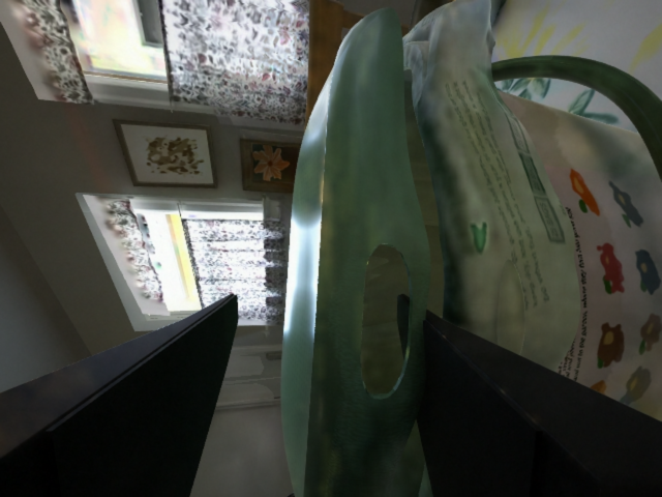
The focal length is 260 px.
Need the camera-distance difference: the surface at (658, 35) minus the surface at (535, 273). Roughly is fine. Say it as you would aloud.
four inches
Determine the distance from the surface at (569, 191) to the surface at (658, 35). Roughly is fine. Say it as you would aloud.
seven inches
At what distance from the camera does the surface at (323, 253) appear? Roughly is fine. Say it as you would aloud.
three inches
